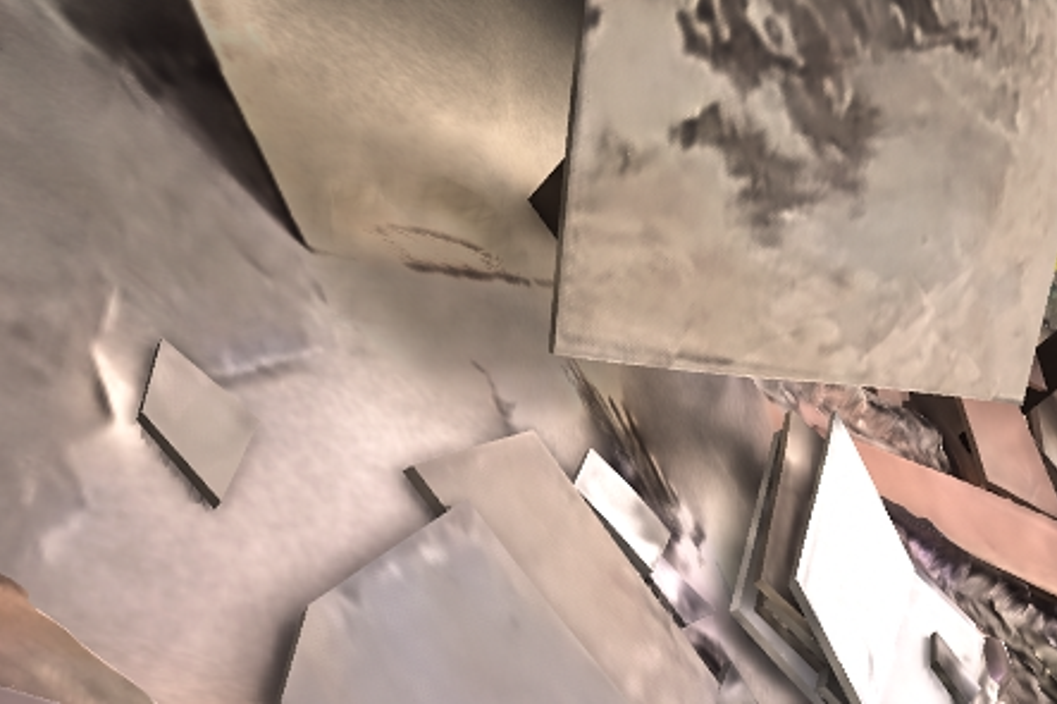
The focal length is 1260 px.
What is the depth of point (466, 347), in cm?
92.9
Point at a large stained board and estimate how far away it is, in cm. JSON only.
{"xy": [843, 189], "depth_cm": 93.9}
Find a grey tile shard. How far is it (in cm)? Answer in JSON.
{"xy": [180, 392], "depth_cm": 72.2}
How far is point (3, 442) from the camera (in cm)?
63.8
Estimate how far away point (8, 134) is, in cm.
79.9
